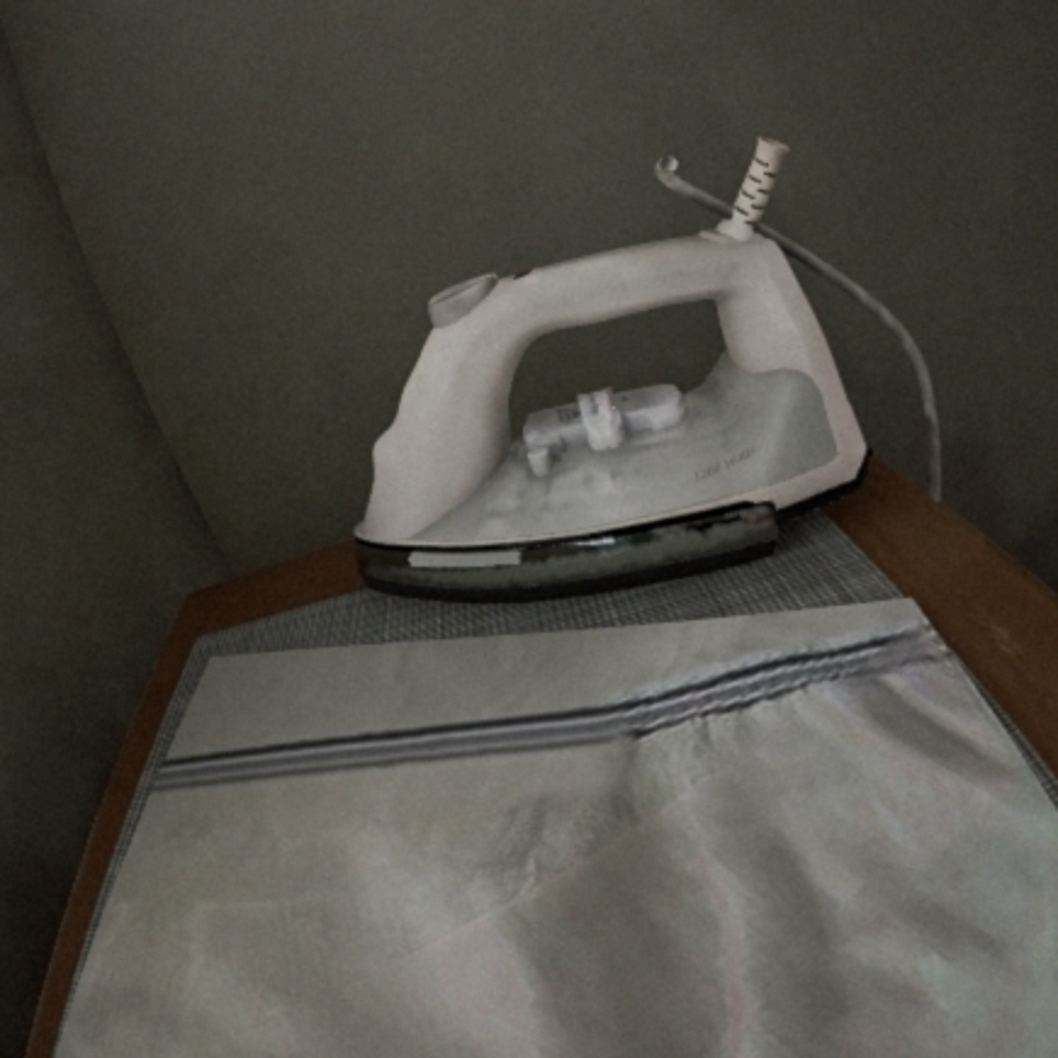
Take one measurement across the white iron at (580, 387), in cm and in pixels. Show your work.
Real span ≈ 13.9 cm
Edge pixels: (547, 265), (636, 588)
Apparent span = √((636 - 547)² + (588 - 265)²) = 335 px
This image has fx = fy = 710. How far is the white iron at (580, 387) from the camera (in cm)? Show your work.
Distance = focal length · real span / apparent span = 710 · 13.9 / 335 = 29.5 cm
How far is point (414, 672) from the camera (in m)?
0.293
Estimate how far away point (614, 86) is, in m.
0.469
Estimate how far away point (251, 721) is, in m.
0.294
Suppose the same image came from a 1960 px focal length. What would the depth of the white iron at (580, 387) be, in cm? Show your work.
Distance = focal length · real span / apparent span = 1960 · 13.9 / 335 = 81.3 cm
